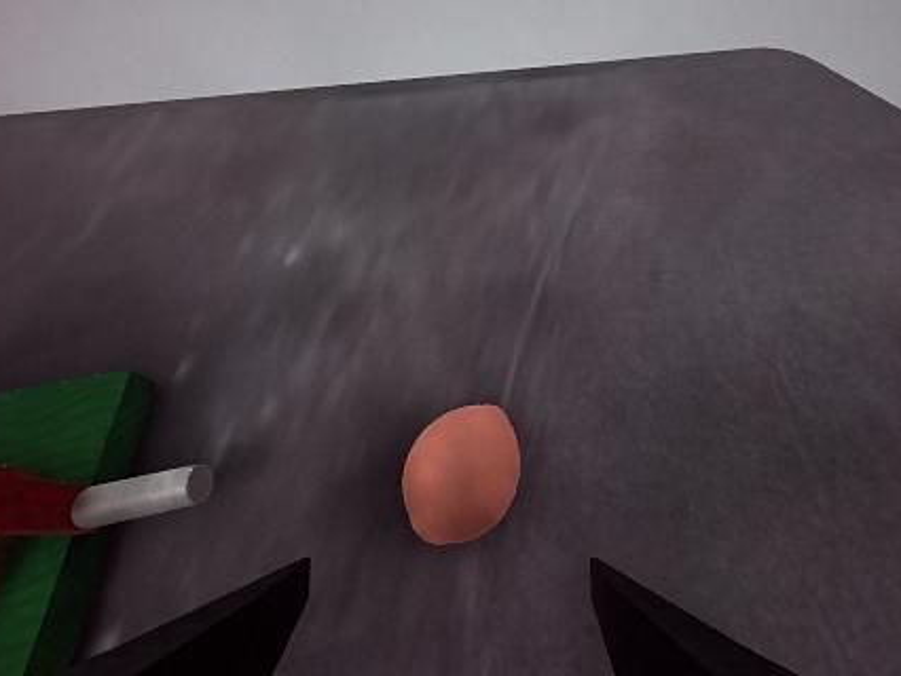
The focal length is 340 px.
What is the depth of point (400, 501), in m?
0.145
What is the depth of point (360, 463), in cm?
15.4
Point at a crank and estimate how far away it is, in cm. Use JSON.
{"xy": [22, 501], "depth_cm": 10.2}
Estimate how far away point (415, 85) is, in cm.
35.3
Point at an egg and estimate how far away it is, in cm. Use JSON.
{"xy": [464, 451], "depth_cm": 11.7}
